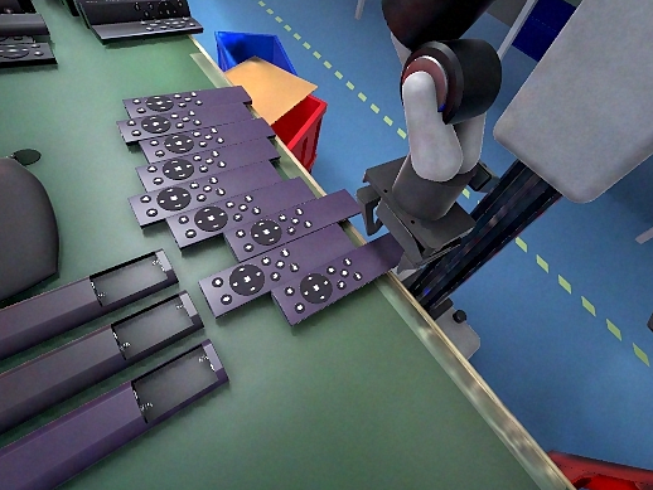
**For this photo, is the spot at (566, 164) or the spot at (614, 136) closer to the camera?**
spot at (614, 136)

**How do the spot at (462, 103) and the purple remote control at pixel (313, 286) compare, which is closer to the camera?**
spot at (462, 103)

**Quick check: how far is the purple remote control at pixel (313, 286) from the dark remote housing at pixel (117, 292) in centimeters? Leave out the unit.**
18.2

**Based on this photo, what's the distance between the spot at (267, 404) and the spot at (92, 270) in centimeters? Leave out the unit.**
21.3

